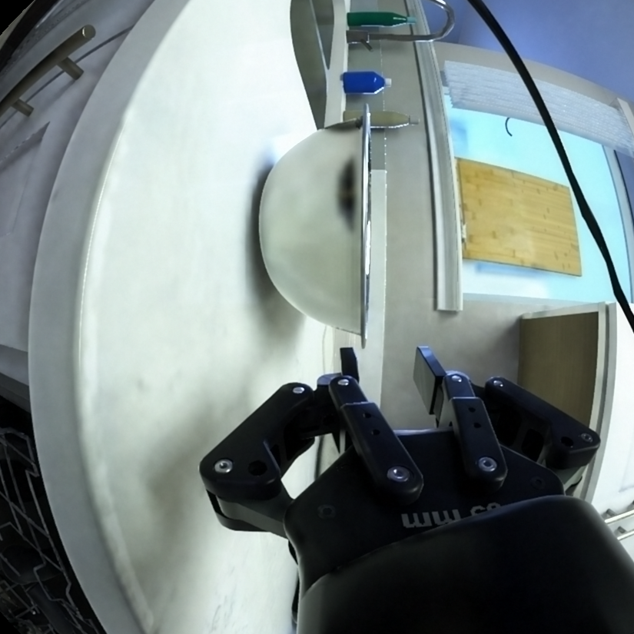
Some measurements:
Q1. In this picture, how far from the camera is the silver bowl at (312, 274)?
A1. 18.4 centimeters.

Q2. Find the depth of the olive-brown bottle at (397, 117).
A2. 65.0 centimeters.

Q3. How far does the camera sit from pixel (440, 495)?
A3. 6.6 centimeters.

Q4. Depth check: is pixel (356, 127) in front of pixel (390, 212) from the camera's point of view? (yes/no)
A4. Yes.

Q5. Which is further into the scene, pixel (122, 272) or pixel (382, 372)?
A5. Pixel (382, 372).

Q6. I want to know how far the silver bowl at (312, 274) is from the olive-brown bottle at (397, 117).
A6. 70.7 centimeters.

